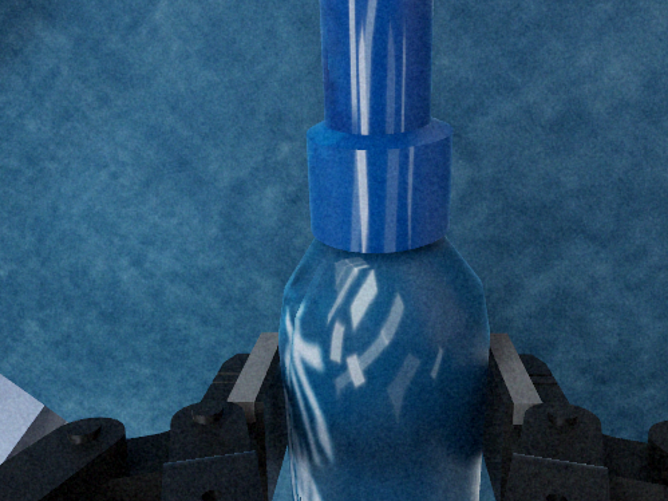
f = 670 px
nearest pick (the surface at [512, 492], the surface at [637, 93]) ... surface at [512, 492]
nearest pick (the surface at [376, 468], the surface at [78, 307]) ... surface at [376, 468]
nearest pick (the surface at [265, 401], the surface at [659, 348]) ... surface at [265, 401]
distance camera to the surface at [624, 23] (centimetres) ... 18
